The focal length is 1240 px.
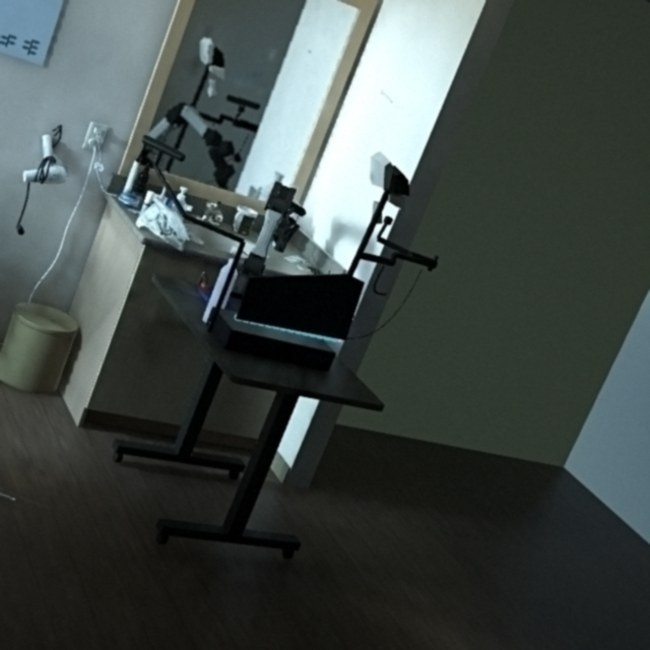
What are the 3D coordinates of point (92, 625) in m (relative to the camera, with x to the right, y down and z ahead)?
(-0.699, 0.905, 3.727)

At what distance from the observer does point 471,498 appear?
594.9 cm

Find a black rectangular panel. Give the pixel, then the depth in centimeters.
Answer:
[273,313], 423.7 centimeters

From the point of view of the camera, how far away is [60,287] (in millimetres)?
5301

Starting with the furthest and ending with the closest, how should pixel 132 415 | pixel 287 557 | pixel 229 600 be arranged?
pixel 132 415
pixel 287 557
pixel 229 600

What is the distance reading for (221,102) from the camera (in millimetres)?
5243

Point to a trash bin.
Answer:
(44, 329)

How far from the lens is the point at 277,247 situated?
5.188 meters

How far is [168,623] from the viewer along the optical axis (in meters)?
3.896

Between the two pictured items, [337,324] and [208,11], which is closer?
[337,324]

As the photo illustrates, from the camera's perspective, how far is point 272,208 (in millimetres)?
4772

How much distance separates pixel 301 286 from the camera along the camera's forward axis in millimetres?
4238

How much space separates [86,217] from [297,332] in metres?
1.366

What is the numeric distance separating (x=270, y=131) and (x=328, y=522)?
1.702 m

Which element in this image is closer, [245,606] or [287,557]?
[245,606]

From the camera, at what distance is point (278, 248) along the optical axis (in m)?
5.187

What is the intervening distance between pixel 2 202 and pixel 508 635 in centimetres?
264.8

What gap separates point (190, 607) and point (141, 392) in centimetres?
122.1

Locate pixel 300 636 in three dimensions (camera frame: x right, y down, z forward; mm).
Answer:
(-83, 1040, 4130)
